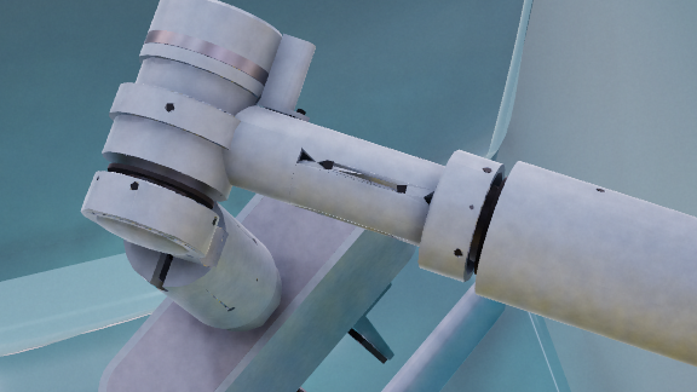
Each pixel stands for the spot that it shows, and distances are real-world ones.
| line length the spot at pixel (261, 230) to the spot at pixel (430, 382) | 337 millimetres |
| lens-to-spot at pixel (430, 382) distance | 1475 millimetres |
| Euclidean distance the spot at pixel (196, 200) to the spot at pixel (271, 136) | 40 millimetres |
| the spot at pixel (140, 133) camera range | 1013 millimetres |
| the spot at pixel (366, 274)–the spot at pixel (140, 133) distance | 205 millimetres |
| front-most of the spot at pixel (366, 274), the spot at pixel (196, 200) | the spot at pixel (196, 200) |
| the spot at pixel (220, 237) depth value | 1056 millimetres |
